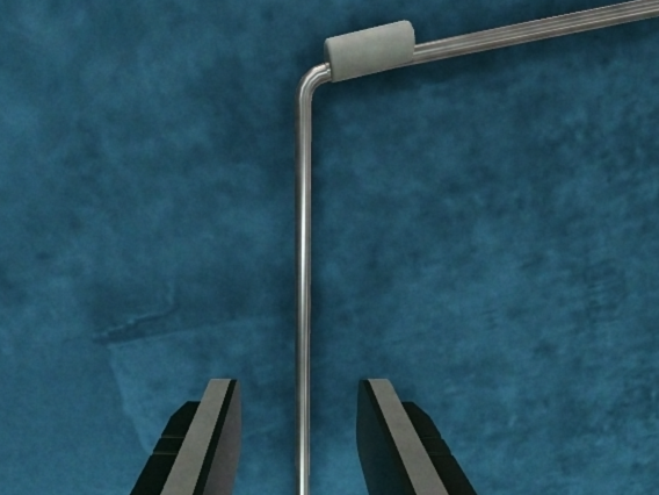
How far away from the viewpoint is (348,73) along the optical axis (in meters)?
0.081

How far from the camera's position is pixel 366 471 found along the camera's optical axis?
7.7 cm

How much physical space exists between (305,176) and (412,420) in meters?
0.063

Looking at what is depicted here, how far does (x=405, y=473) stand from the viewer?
56mm

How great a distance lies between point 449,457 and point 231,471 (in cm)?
4.7

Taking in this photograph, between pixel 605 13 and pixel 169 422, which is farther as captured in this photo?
pixel 605 13

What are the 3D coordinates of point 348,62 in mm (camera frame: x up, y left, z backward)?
(45, -4, -79)

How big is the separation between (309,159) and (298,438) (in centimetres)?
8.3

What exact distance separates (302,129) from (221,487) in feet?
0.266

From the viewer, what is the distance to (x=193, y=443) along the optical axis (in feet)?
0.188

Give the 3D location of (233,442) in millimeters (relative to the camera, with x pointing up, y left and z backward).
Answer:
(-45, 23, -73)

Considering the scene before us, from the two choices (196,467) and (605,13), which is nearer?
(196,467)

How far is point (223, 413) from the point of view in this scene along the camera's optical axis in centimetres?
6.5

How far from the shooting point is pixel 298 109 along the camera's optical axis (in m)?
0.081

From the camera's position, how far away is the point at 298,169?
0.275ft

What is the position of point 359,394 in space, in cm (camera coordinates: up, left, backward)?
(-3.7, -0.7, -8.4)

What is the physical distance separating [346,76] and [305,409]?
93 mm

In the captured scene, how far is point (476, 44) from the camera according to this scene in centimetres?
8.5

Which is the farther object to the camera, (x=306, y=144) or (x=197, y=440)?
(x=306, y=144)

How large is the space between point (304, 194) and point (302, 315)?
34 millimetres

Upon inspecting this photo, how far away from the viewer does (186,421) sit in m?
0.067
